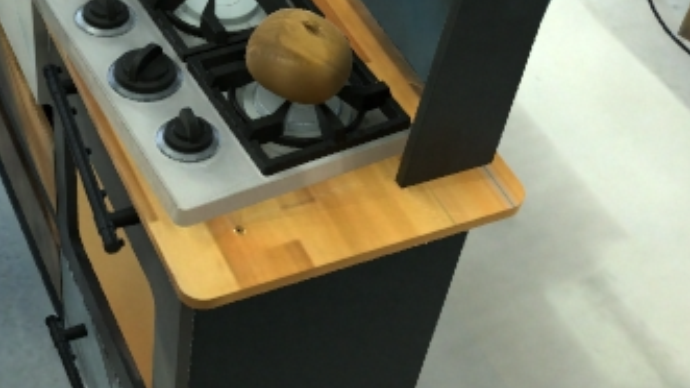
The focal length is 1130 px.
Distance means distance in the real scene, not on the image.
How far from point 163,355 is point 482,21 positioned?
1.330ft

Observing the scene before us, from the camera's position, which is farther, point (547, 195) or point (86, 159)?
point (547, 195)

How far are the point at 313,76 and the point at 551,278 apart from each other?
86.1cm

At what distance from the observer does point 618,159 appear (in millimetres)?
1843

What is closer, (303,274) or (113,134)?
(303,274)

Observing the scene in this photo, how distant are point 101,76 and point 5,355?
621 mm

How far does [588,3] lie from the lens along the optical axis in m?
2.132

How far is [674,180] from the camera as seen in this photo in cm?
182.9

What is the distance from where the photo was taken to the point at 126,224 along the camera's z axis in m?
0.933

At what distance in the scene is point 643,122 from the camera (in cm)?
191.8

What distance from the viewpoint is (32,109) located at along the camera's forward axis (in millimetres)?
1281

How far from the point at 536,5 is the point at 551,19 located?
1.293 metres

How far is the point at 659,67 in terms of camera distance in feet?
6.653

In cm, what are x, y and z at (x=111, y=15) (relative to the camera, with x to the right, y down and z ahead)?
(-19.7, -15.0, 96.2)

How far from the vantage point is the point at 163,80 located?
3.031 ft

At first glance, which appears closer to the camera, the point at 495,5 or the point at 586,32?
the point at 495,5

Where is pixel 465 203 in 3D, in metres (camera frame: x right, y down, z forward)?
(0.098, 0.008, 0.914)
